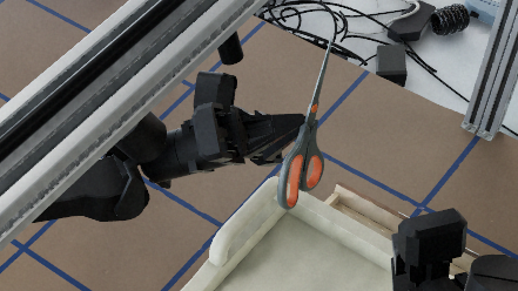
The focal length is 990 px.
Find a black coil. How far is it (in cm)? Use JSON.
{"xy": [458, 15], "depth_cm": 203.8}
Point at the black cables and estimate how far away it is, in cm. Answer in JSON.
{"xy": [269, 8], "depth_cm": 201.4}
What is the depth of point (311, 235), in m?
1.302
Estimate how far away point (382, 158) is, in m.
1.763
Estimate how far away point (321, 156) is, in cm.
113.5
